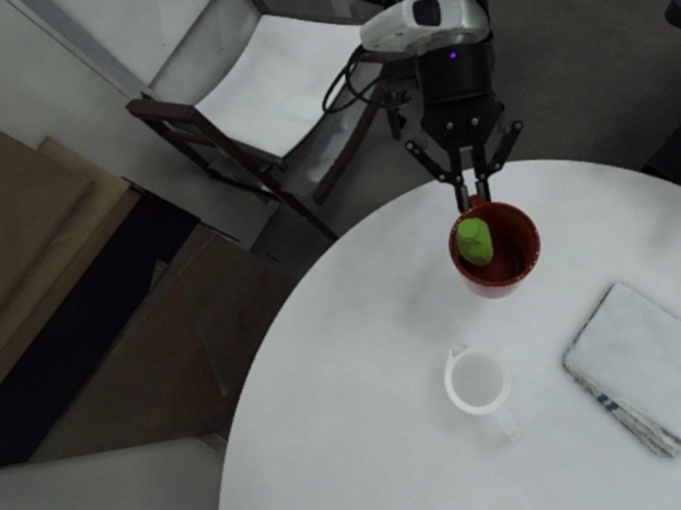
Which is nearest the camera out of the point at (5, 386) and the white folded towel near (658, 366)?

white folded towel near (658, 366)

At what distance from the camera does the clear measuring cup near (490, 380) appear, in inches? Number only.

19.9

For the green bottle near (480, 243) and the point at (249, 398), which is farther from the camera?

point at (249, 398)

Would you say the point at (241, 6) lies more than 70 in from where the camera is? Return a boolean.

False

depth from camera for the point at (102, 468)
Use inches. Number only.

40.7

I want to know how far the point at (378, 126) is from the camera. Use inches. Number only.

62.7

